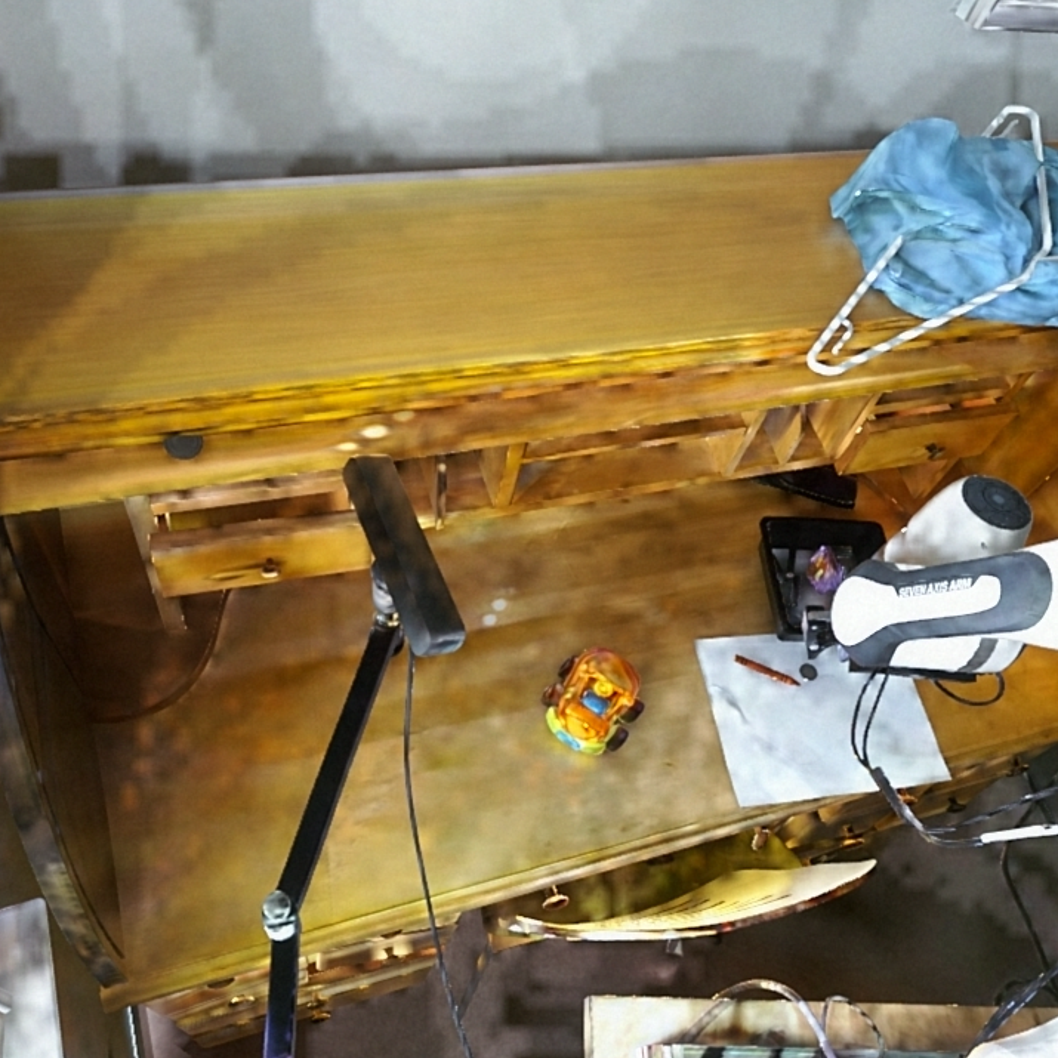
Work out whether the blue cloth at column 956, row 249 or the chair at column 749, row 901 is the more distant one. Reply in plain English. The chair sits farther back.
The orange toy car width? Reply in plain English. Somewhere near 9.6 cm.
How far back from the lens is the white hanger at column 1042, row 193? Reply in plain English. Close to 95.6 cm.
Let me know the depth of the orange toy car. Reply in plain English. Roughly 112.0 cm.
